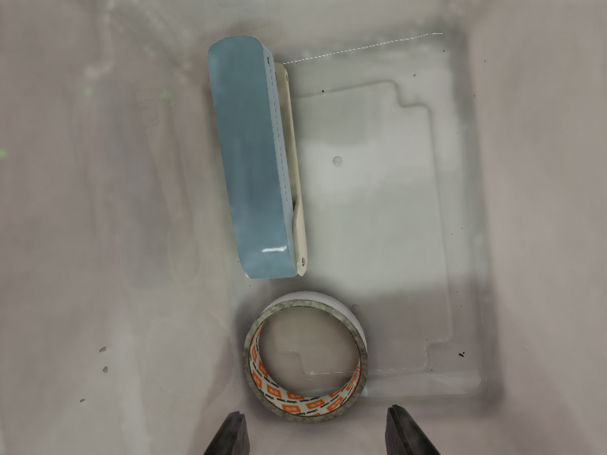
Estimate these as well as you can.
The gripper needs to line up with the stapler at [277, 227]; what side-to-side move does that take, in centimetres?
1.9 centimetres left.

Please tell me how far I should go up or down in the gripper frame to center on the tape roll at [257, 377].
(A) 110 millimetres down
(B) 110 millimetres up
A

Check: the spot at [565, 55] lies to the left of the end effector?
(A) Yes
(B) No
B

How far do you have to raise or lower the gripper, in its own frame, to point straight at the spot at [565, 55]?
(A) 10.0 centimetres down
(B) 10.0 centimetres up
B

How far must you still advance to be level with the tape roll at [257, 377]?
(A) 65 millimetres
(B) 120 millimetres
B

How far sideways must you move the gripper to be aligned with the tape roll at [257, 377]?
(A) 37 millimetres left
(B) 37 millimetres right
A

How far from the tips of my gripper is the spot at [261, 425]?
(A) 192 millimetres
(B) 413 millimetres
A

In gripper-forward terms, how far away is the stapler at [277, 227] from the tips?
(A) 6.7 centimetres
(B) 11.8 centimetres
B

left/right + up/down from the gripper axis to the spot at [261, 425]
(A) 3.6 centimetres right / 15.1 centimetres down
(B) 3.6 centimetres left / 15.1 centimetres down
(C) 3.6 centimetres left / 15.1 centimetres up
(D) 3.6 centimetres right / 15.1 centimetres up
B

